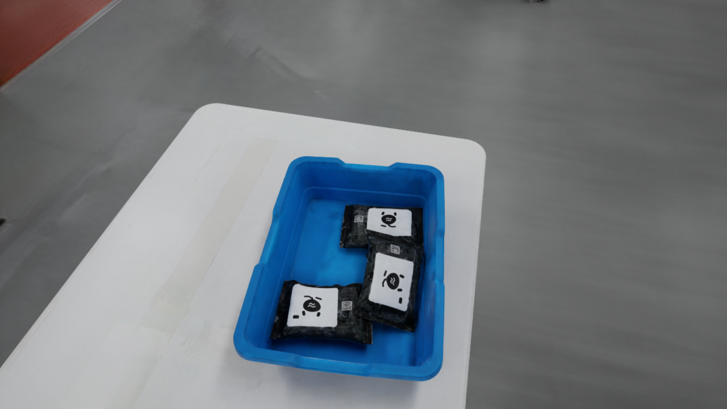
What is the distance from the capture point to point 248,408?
0.51 meters

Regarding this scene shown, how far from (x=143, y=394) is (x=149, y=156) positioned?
1.56 meters

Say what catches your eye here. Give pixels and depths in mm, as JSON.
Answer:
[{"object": "black packet", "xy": [327, 316], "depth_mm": 551}]

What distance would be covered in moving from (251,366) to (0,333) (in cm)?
132.1

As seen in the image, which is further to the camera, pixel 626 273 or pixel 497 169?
pixel 497 169

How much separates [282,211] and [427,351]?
275 mm

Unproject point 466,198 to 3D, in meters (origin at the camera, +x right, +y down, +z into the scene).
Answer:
(0.172, -0.010, 0.716)

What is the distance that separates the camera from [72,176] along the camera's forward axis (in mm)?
1802

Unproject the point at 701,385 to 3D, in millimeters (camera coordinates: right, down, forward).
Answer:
(973, 522, 1230)

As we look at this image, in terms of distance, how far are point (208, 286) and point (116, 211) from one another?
1.30 m

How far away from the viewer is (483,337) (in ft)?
4.37

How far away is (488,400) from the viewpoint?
121.5 centimetres

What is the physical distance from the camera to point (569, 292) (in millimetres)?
1425

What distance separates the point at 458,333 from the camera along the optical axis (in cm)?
56.8

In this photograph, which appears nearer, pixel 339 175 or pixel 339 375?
pixel 339 375

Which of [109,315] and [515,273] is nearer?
[109,315]

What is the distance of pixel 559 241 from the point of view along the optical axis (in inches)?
61.16

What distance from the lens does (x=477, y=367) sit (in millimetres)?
1274
